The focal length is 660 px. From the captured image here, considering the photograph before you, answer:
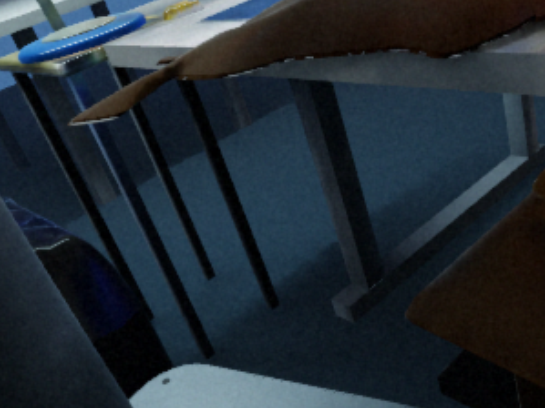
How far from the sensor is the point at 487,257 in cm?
48.1

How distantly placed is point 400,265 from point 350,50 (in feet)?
3.031

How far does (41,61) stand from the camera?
4.343ft

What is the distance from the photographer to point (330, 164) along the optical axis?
54.77 inches

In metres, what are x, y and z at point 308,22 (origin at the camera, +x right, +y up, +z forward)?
(0.047, 0.223, 0.826)

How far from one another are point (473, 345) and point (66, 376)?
29.1 centimetres

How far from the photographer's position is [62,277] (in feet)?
4.344

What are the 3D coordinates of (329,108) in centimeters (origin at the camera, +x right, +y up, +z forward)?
(11.9, 19.5, 135.6)

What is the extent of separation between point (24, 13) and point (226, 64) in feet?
5.427

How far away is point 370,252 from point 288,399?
710mm

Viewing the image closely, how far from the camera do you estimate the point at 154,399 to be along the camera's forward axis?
0.936 metres

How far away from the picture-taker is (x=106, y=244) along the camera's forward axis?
1.706 meters

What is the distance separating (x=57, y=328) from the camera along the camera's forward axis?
49.4 cm

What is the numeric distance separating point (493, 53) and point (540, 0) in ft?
0.315

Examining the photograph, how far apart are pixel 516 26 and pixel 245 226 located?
102.1 centimetres

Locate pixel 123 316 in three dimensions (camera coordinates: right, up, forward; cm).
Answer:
(-30.2, -23.2, 138.8)

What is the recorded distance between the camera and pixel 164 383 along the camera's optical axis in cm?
96.1

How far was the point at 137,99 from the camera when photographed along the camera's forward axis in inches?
33.12
